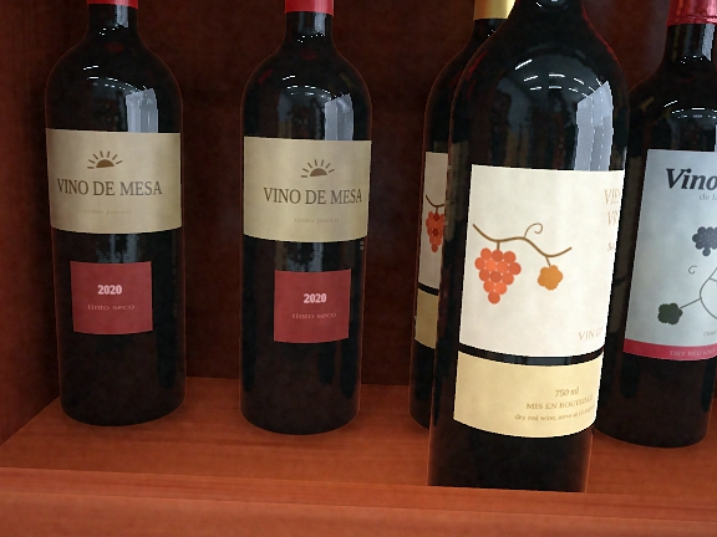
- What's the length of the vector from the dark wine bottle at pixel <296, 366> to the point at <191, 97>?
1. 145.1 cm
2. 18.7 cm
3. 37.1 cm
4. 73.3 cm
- 2. 18.7 cm
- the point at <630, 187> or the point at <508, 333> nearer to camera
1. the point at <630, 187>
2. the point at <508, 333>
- 2. the point at <508, 333>
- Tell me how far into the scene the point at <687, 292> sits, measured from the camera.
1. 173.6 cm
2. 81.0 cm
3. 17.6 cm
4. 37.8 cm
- 4. 37.8 cm
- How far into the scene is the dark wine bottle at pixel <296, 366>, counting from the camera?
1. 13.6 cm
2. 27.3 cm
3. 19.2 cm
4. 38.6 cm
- 4. 38.6 cm
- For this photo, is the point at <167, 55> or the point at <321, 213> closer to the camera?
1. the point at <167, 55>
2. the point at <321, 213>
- 2. the point at <321, 213>
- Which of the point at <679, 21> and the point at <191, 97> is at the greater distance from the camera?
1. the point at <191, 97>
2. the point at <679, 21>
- 1. the point at <191, 97>
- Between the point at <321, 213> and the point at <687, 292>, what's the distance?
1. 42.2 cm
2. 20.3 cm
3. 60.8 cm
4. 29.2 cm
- 2. 20.3 cm
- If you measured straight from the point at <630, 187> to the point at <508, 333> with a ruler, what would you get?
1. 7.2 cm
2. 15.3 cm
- 2. 15.3 cm
